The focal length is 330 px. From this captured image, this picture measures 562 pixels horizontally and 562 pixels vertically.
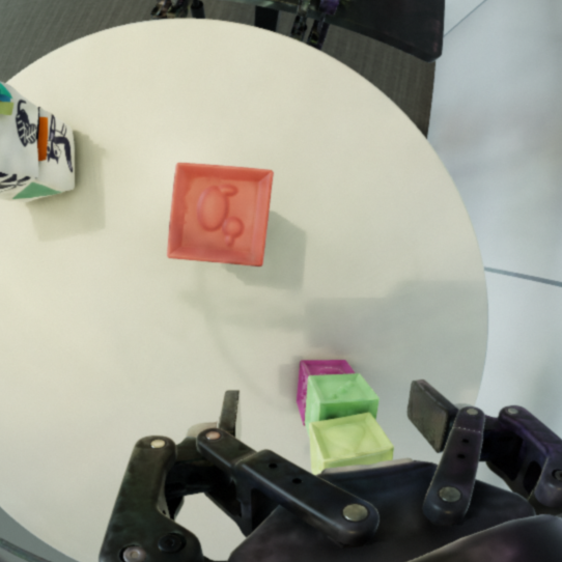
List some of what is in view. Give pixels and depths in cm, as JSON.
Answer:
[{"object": "red cube", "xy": [206, 219], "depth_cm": 17.4}, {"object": "green cube", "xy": [333, 399], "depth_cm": 26.4}]

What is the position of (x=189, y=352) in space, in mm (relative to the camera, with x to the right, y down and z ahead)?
(-101, 78, 346)

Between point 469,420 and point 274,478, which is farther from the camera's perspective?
point 469,420

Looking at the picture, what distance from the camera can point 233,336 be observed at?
0.349 m

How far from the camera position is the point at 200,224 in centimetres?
17.6

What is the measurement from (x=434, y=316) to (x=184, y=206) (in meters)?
0.323

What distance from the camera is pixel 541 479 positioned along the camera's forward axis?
0.063 m

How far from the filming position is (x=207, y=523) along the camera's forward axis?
0.385 meters

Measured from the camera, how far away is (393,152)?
0.339 meters

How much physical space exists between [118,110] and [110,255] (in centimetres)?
16.4

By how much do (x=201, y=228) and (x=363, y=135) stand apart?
245mm

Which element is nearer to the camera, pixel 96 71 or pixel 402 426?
pixel 96 71

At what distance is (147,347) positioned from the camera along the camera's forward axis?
13.41 inches

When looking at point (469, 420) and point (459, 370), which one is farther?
point (459, 370)

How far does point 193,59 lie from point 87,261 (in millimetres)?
255

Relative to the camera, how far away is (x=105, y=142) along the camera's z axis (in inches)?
11.98

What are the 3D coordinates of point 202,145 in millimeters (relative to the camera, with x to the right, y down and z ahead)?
(-80, -142, 318)

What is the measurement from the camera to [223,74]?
0.308 meters
